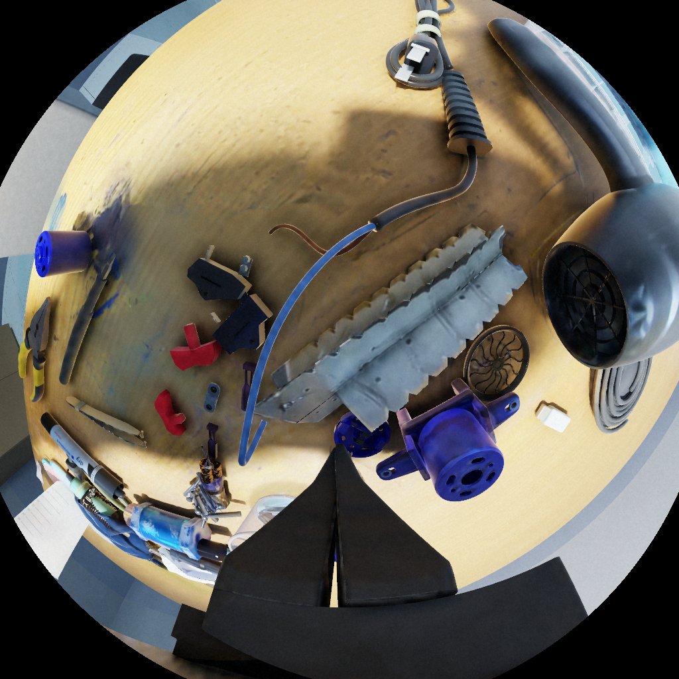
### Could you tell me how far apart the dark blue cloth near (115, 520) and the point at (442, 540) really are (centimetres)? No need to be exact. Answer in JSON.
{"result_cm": 33}

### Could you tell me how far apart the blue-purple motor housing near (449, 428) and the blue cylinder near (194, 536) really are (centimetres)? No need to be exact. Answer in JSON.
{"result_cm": 20}

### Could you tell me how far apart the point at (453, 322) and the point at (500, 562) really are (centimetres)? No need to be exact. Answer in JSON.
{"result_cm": 34}

